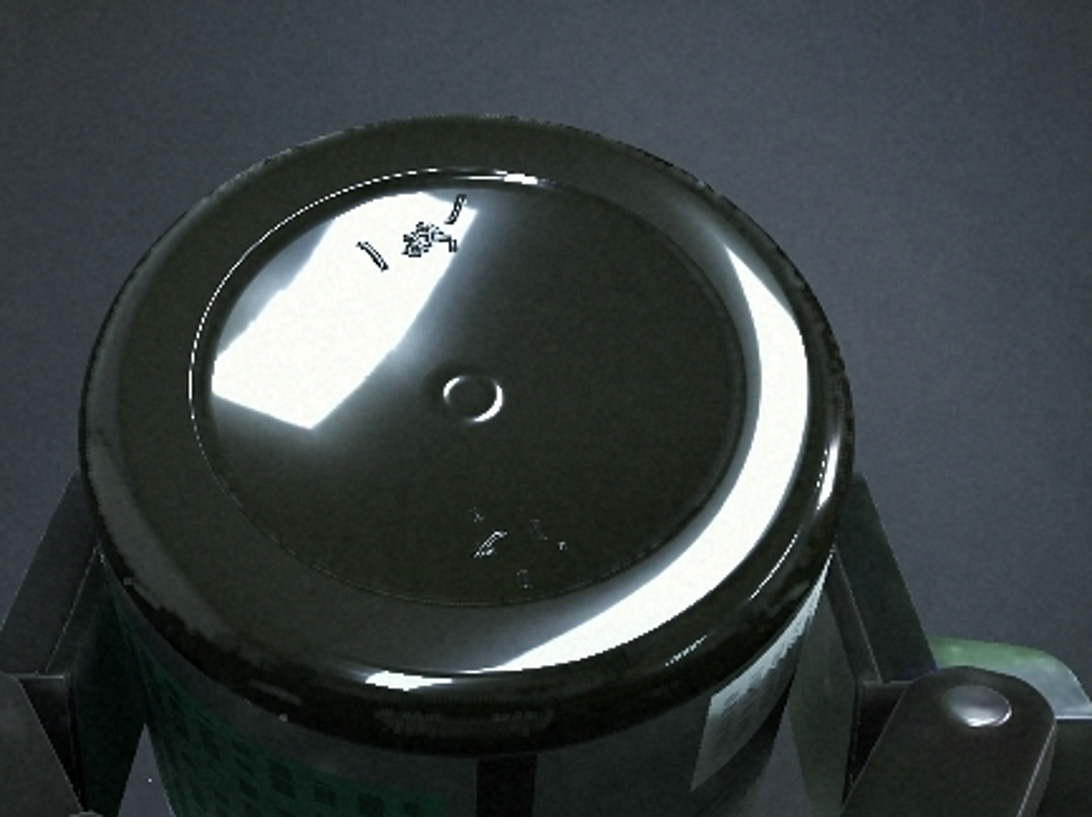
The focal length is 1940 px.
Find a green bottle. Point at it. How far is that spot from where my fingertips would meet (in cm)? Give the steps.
Where the fingertips would meet: at (466, 531), depth ≈ 19.1 cm
Green bottle: at (346, 462), depth ≈ 15.5 cm
Forward = object depth - fingertip depth = 15.5 - 19.1 = -3.6 cm
Right of the fingertips ≈ -0.9 cm
Down from the fingertips ≈ -0.7 cm
Total distance = sqrt(forward^2 + right^2 + down^2) = sqrt((-3.6)^2 + (-0.9)^2 + (-0.7)^2) = 3.8 cm
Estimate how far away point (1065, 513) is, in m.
0.30
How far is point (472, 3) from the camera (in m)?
0.37
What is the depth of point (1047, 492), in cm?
30.6
